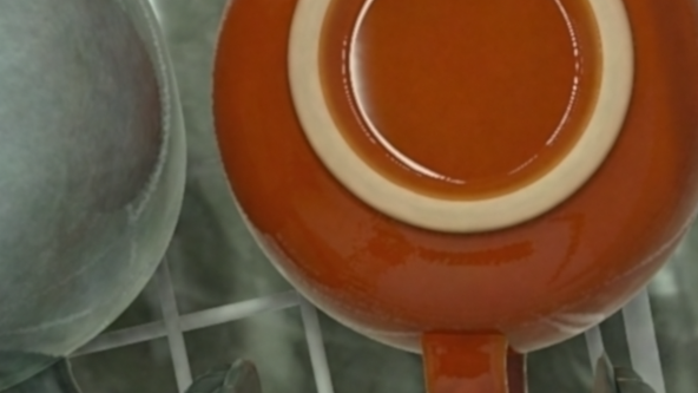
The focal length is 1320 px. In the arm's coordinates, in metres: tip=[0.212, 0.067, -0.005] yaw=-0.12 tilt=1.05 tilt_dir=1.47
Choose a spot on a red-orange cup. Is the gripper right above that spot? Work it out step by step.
Red-orange cup: at (427, 70)
Spot straight below the gripper: (466, 361)
Error right in the picture ~ -0.005 m
Error up in the picture ~ 0.043 m
Picture right, in the arm's axes = (cos(yaw), sin(yaw)) = (cos(-0.12), sin(-0.12)) = (0.993, -0.120)
Picture up, in the arm's axes = (-sin(yaw), cos(yaw)) = (0.120, 0.993)
Move = error right * picture right + error up * picture up = -0.005 * (0.993, -0.120) + 0.043 * (0.120, 0.993) = (0.000, 0.043) m
Goal = tip + move = (0.212, 0.067) + (0.000, 0.043) = (0.212, 0.110) m
Length of the move = sqrt(0.000**2 + 0.043**2) = 0.043 m
Lined up (within 0.02 m)? 0.043 >= 0.02, so no
